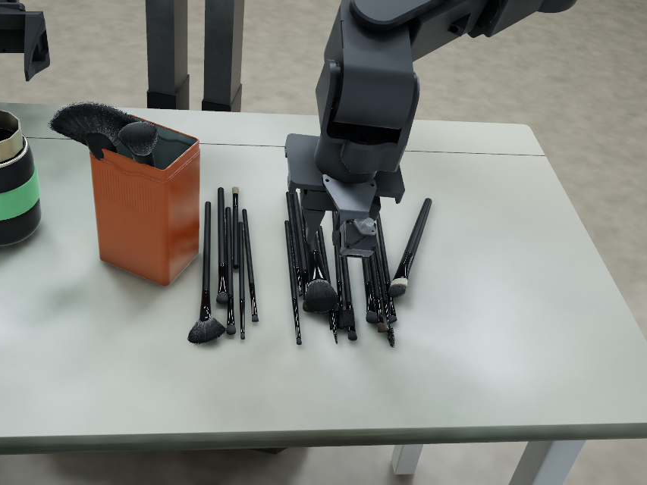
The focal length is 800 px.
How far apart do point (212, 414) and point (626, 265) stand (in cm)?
166.4

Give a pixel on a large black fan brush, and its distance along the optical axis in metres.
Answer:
(74, 119), 0.708 metres

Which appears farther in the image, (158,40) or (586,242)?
(158,40)

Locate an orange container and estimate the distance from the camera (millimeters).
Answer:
(146, 236), 763 millimeters

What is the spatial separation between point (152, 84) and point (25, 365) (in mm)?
727

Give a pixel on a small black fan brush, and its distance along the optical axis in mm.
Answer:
(201, 331), 751 mm

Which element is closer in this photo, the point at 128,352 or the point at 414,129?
the point at 128,352

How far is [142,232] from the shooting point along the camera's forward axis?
76.2cm

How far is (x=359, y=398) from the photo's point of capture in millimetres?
716

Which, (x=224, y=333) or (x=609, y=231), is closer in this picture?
(x=224, y=333)

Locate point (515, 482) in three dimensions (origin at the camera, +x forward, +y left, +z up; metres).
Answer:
(0.942, -0.227, -0.283)

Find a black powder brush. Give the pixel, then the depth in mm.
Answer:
(320,286), 796 mm

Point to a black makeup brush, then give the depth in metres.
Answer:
[297, 213], 0.896 metres

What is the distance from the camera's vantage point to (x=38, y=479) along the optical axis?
56.64 inches

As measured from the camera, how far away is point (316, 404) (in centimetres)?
70.7

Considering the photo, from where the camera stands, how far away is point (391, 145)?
0.66 m

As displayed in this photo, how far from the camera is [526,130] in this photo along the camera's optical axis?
110.7cm

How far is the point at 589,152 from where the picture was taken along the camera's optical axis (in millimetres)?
2501

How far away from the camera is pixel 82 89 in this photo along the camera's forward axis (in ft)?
8.04

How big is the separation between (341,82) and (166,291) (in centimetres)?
29.8

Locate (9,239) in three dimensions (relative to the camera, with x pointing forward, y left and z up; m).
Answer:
(0.803, 0.314, 0.003)

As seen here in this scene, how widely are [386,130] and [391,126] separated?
0.070 ft
